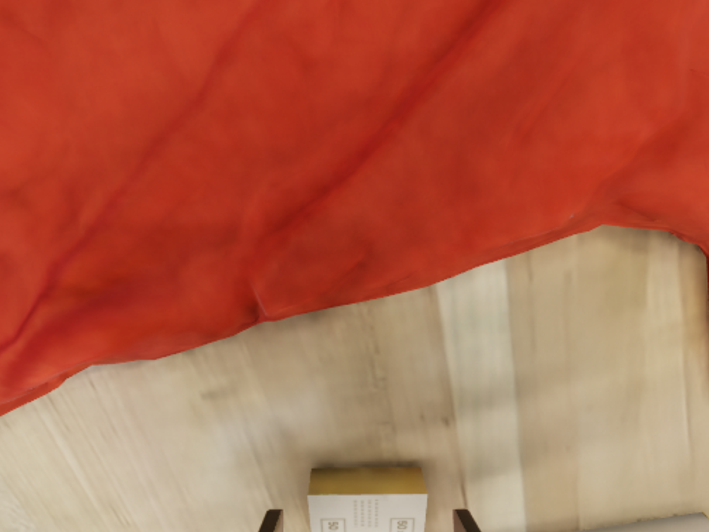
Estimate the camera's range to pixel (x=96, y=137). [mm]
roughly 92 mm

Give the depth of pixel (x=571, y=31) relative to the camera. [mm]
roughly 76 mm

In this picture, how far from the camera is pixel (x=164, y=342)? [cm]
roughly 11.0 cm

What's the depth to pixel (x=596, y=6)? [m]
roughly 0.074 m

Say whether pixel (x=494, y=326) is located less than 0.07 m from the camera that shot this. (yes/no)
no

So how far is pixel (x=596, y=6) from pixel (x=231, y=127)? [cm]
roughly 10.1 cm

